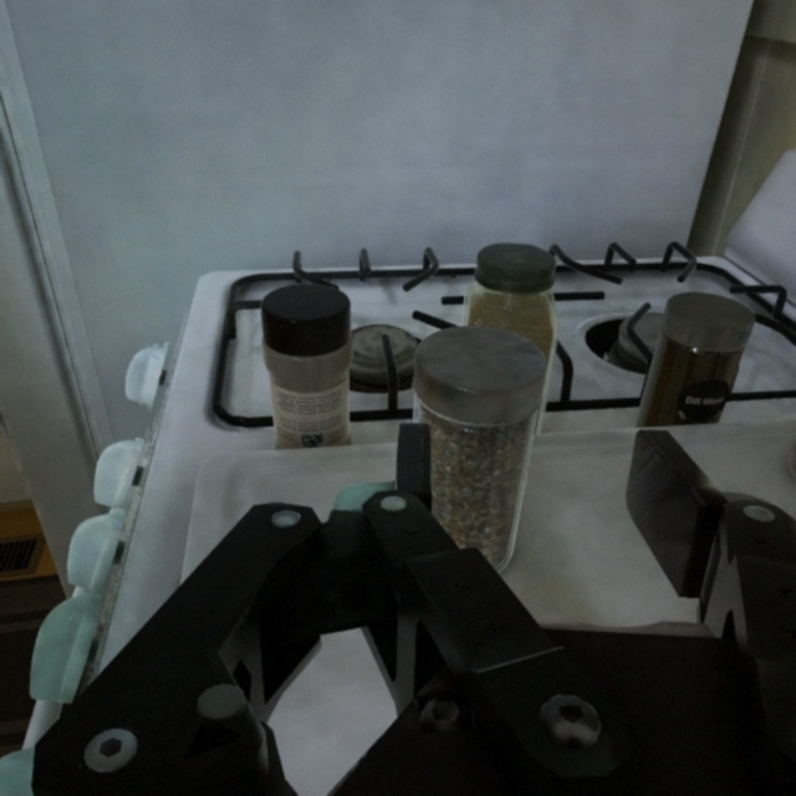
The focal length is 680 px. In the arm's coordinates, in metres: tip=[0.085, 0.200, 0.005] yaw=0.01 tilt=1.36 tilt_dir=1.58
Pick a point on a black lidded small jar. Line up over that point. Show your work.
Black lidded small jar: at (301, 382)
Going straight down, the gripper lands at: (486, 698)
Error right in the picture ≈ -0.081 m
Error up in the picture ≈ 0.147 m
Picture right, in the arm's axes = (cos(yaw), sin(yaw)) = (cos(0.01), sin(0.01)) = (1.000, 0.010)
Picture up, in the arm's axes = (-sin(yaw), cos(yaw)) = (-0.010, 1.000)
Move = error right * picture right + error up * picture up = -0.081 * (1.000, 0.010) + 0.147 * (-0.010, 1.000) = (-0.082, 0.146) m
New position = tip + move = (0.085, 0.200) + (-0.082, 0.146) = (0.003, 0.346) m
Distance to move = sqrt((-0.082)^2 + 0.146^2) = 0.167 m
Lined up before the move (within 0.02 m)? 0.167 >= 0.02, so no
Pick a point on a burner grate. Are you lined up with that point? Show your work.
Burner grate: at (231, 299)
Going straight down, the gripper lands at: (486, 698)
Error right in the picture ≈ -0.173 m
Error up in the picture ≈ 0.378 m
Picture right, in the arm's axes = (cos(yaw), sin(yaw)) = (cos(0.01), sin(0.01)) = (1.000, 0.010)
Picture up, in the arm's axes = (-sin(yaw), cos(yaw)) = (-0.010, 1.000)
Move = error right * picture right + error up * picture up = -0.173 * (1.000, 0.010) + 0.378 * (-0.010, 1.000) = (-0.177, 0.376) m
New position = tip + move = (0.085, 0.200) + (-0.177, 0.376) = (-0.092, 0.576) m
Distance to move = sqrt((-0.177)^2 + 0.376^2) = 0.416 m
Lined up (within 0.02 m)? 0.416 >= 0.02, so no
